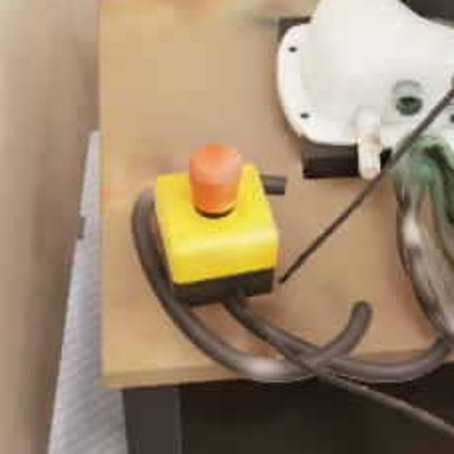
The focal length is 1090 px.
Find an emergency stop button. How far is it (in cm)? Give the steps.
Position in the image: (224, 200)
Opposite edges: (159, 237), (270, 211)
Size in pixels = √((270 − 159)² + (237 − 211)²) = 114 px
Physical size ≈ 7.8 cm
Depth = focal length × physical size / size in pixels = 1090 × 7.8 / 114 = 74.6 cm
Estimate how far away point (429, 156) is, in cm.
83.4
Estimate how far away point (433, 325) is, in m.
0.74
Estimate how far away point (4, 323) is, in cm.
101.3
